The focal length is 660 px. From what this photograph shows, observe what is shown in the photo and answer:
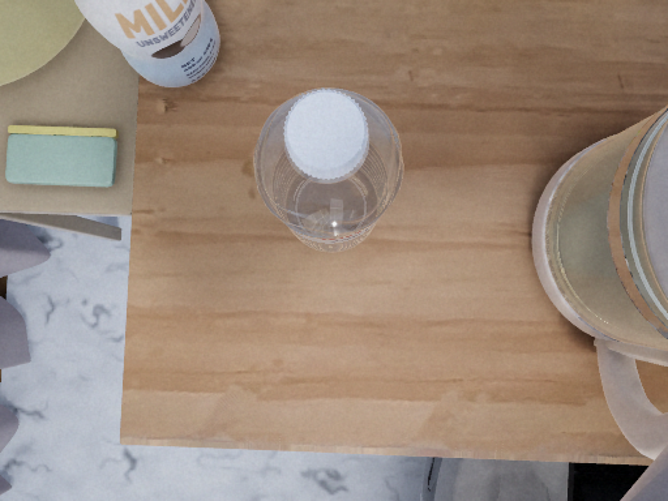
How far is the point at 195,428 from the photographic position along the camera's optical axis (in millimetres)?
458

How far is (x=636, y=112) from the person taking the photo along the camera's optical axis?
0.468 metres

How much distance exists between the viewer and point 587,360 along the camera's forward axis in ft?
1.505

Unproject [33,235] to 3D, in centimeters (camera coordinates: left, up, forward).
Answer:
(53.7, 2.7, 117.2)

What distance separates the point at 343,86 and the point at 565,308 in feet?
0.711

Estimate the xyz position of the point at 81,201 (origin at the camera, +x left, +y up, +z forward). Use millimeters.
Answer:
(191, 37, 497)

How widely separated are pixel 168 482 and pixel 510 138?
957 millimetres

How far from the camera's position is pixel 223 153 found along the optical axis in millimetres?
468

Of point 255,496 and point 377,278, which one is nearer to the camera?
point 377,278

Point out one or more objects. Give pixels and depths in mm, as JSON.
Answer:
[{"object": "clear glass container", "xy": [573, 242], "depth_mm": 382}]

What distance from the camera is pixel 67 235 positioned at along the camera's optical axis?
47.16 inches

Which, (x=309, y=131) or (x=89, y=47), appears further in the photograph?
(x=89, y=47)

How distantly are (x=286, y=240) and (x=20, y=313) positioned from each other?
35.01 inches

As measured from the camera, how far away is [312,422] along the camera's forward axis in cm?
45.8

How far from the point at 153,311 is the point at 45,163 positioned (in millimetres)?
142

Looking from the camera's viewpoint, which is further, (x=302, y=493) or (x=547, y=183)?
(x=302, y=493)

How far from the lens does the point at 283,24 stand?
473 millimetres

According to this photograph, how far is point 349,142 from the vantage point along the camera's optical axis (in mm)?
235
